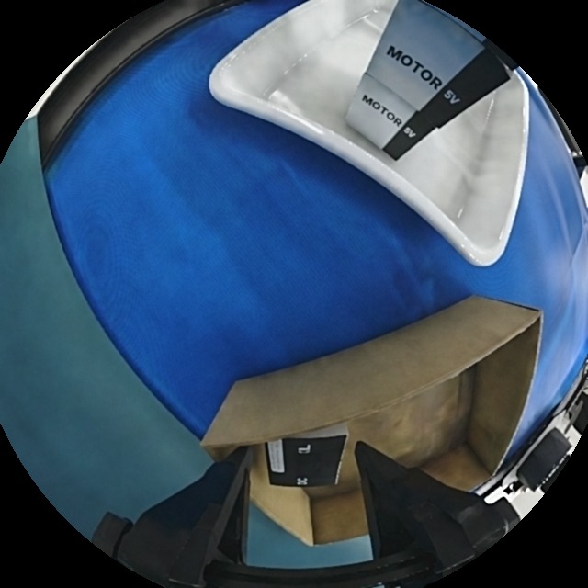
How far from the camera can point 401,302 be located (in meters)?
0.149

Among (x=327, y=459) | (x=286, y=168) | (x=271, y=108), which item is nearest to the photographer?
(x=271, y=108)

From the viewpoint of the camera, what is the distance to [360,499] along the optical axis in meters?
0.171

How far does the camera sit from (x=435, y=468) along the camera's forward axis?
0.550ft

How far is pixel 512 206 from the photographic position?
93 mm

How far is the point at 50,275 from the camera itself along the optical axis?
11.2 cm

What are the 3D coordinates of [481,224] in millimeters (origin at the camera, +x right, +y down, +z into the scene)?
(135, -50, 113)

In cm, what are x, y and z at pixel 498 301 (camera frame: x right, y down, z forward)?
(15.3, 0.6, 11.6)

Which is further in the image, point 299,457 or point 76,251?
point 76,251

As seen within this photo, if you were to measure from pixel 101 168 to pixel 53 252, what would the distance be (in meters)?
0.091

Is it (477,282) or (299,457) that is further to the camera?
(477,282)

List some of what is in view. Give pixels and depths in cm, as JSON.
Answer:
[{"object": "box", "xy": [369, 102], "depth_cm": 8.8}]

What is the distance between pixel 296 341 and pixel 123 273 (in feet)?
0.498

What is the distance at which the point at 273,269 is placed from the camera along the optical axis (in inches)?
5.70

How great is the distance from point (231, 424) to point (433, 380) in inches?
4.22

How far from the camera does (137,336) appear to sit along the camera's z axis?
15.5 centimetres

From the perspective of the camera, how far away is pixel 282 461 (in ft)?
0.350

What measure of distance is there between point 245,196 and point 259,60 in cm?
10.6
